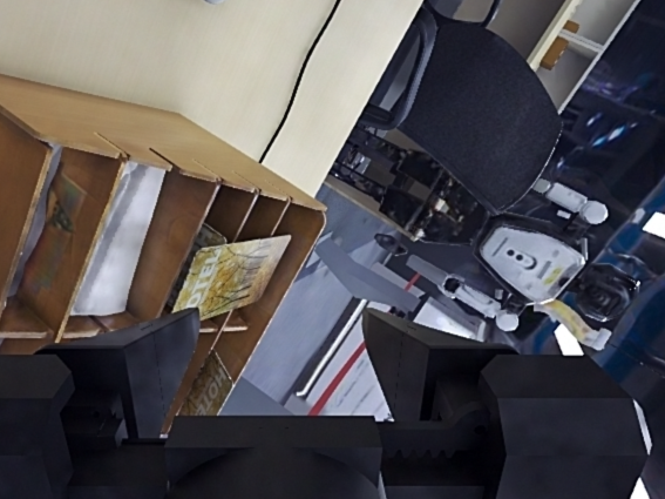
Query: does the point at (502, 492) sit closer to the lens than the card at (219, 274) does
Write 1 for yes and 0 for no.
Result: 1
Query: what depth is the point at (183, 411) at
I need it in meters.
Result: 0.343 m, roughly.
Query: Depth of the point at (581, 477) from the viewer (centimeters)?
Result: The camera is 11.4 cm from the point at (581, 477).
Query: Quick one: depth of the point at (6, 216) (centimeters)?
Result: It's 17.5 cm away.
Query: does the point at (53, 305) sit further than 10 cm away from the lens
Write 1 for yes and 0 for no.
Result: 1
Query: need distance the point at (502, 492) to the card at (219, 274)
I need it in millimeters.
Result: Close to 171 mm.
